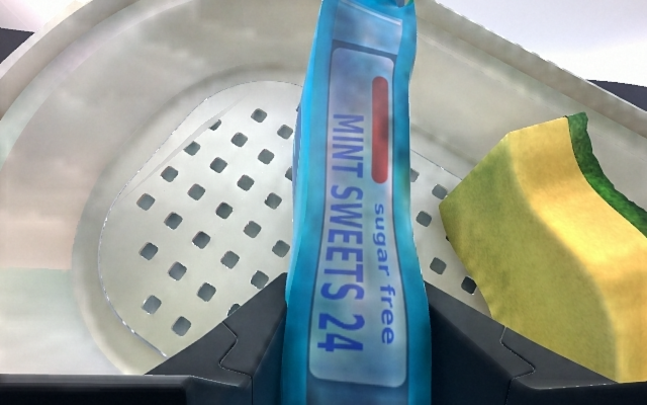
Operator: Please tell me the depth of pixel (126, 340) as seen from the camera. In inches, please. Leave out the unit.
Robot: 6.4
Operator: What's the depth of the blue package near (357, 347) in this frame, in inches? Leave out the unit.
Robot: 3.1
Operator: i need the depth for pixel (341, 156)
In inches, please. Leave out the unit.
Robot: 3.6
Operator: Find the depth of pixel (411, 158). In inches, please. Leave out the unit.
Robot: 7.7
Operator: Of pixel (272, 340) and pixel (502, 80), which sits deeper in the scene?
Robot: pixel (502, 80)
